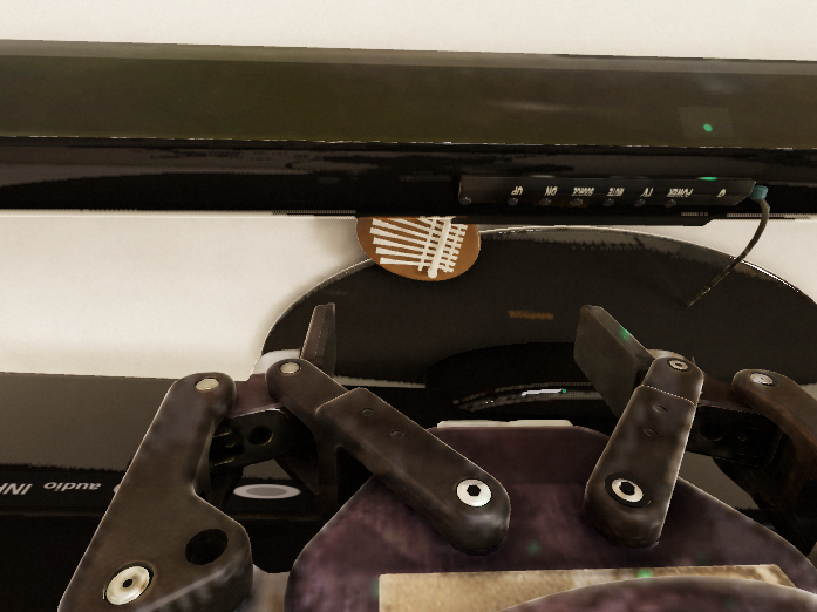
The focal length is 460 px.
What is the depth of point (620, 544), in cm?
7.2
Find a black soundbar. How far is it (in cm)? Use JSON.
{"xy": [488, 111], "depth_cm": 17.9}
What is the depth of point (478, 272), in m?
0.279
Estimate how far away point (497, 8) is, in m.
0.227
